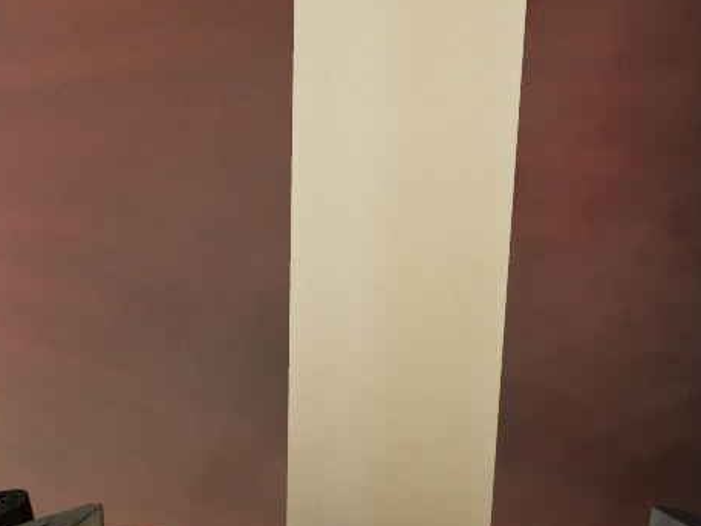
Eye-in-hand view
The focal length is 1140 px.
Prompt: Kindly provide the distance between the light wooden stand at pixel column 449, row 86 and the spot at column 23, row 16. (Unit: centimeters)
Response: ~37.1cm

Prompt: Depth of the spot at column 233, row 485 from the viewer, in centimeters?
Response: ~38.9cm

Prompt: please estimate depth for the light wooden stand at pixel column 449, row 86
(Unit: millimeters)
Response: ~97mm

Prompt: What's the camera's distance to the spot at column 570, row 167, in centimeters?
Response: ~27.4cm

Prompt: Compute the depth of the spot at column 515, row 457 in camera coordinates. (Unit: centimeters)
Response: ~30.0cm

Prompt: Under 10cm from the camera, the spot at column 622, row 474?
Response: No

